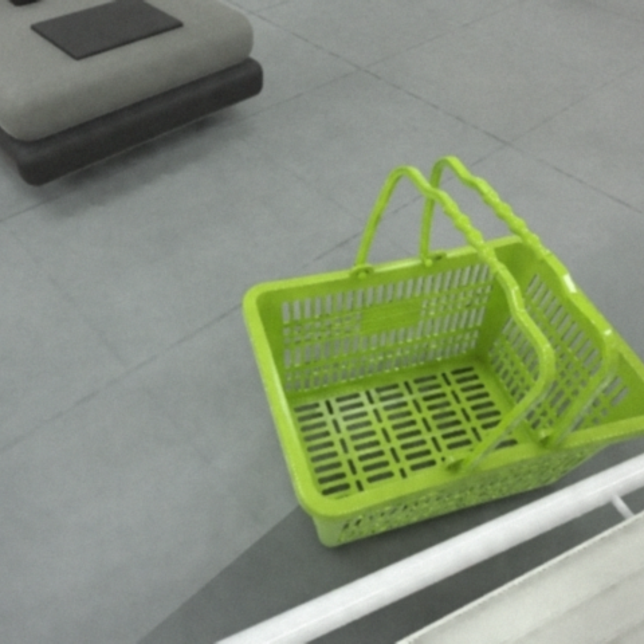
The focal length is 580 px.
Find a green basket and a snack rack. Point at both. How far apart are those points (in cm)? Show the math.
Green basket: at (544, 446), depth: about 48.0 cm
Snack rack: at (549, 515), depth: about 24.1 cm
Offset across the image: about 10.1 cm
Depth offset = 48.0 - 24.1 = 23.9 cm
Straight-line distance = sqrt(offset across the image^2 + depth offset^2) = sqrt(10.1^2 + 23.9^2) = 25.9 cm
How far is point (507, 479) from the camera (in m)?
0.57
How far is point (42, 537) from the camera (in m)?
0.60
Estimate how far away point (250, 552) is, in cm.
59.9
